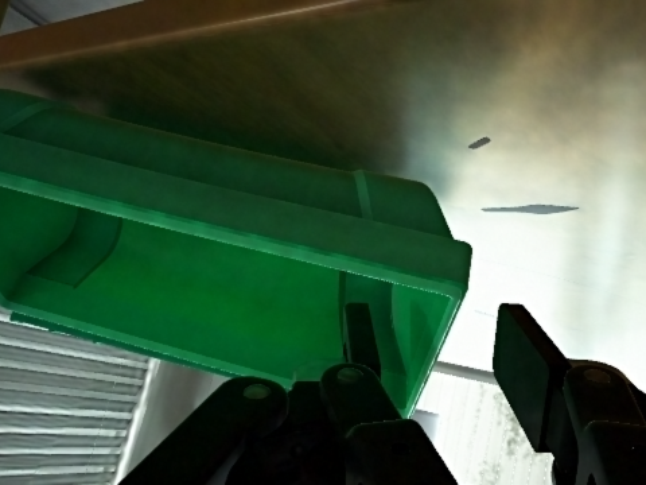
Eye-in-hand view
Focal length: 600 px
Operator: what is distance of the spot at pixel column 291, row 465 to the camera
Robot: The spot at pixel column 291, row 465 sits about 11.3 cm away.
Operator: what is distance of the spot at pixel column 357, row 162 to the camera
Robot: The spot at pixel column 357, row 162 sits about 15.6 cm away.
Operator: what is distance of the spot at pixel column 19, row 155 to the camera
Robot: The spot at pixel column 19, row 155 sits about 13.4 cm away.
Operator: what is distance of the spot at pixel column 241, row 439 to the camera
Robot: The spot at pixel column 241, row 439 sits about 10.1 cm away.
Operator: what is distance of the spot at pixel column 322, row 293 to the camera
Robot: The spot at pixel column 322, row 293 sits about 19.4 cm away.
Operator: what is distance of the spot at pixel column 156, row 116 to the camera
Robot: The spot at pixel column 156, row 116 sits about 16.1 cm away.
